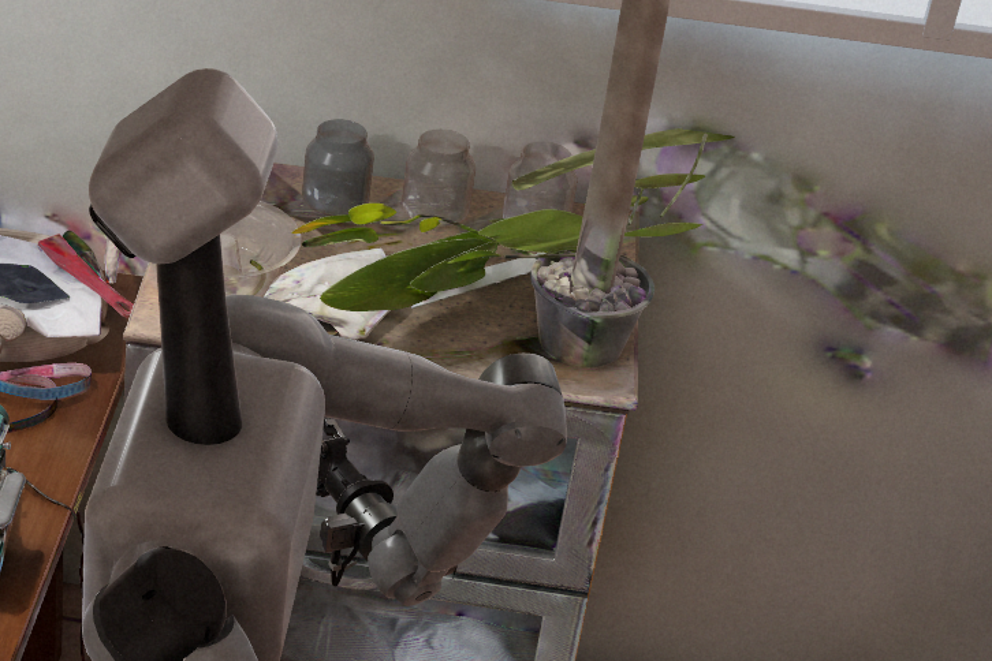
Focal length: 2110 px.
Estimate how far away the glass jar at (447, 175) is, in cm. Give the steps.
Actual size ≈ 10.2 cm
Endpoints: (406, 171), (473, 179)
Apparent size = √((473 - 406)² + (179 - 171)²) = 67 px
Depth = focal length · actual size / apparent size = 2110 · 10.2 / 67 = 321.2 cm
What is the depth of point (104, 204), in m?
1.899
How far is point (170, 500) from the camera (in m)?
1.965
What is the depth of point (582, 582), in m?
3.053
